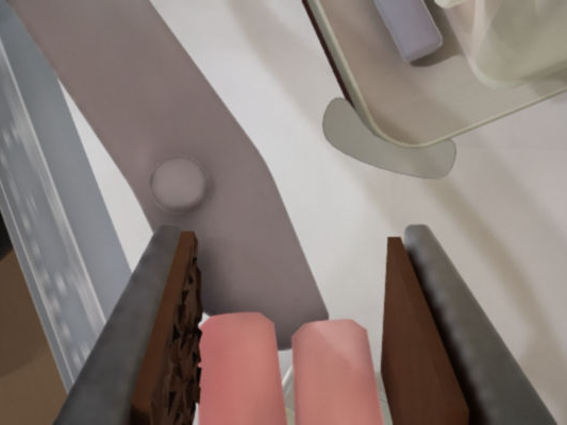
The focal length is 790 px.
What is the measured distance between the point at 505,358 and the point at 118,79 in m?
0.09

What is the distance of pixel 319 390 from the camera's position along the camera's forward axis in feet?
0.40

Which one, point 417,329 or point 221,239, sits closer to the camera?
point 417,329

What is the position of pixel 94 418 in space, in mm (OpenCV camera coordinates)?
(-18, 20, 75)

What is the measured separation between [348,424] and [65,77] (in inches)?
3.02

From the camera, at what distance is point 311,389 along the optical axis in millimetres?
122

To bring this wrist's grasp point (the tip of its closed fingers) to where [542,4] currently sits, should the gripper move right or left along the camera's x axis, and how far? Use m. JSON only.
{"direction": "right", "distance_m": 0.062}

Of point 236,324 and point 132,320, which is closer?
point 132,320

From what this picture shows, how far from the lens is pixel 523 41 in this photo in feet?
0.71

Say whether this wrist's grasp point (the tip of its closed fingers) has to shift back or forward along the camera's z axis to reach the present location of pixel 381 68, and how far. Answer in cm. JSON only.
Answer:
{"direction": "forward", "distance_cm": 12.1}

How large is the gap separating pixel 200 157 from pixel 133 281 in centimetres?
3.8

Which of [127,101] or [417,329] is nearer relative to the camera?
[417,329]

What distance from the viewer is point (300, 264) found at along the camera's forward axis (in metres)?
0.13

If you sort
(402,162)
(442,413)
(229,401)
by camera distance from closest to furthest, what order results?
(442,413)
(229,401)
(402,162)

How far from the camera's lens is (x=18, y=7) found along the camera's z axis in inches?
5.61

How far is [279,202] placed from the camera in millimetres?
134

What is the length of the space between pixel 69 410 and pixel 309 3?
0.684 feet

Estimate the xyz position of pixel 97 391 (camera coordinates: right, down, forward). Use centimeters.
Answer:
(-1.9, 1.8, 7.9)

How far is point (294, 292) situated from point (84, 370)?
5.2 cm

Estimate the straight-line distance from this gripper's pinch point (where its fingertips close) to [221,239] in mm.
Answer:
16

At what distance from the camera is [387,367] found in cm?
12.2

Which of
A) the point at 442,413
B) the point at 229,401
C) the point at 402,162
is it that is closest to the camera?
the point at 442,413

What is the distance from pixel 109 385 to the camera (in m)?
0.08

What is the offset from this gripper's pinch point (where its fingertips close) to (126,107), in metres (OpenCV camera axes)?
(-0.029, -0.033, 0.010)

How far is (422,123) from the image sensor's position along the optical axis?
24.6cm

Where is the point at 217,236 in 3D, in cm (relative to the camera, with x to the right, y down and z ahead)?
(-1.1, 0.4, 13.2)
